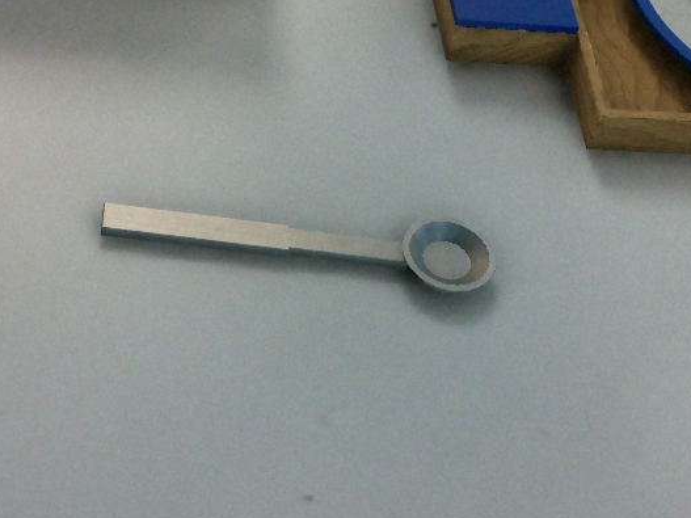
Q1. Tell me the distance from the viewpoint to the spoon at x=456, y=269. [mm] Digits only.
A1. 557

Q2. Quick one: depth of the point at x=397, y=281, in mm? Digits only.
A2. 553

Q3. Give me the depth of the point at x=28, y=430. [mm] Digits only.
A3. 492

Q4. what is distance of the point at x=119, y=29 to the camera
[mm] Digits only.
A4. 598

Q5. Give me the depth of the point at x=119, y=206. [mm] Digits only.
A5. 543

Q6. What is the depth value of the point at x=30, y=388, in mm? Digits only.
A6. 501

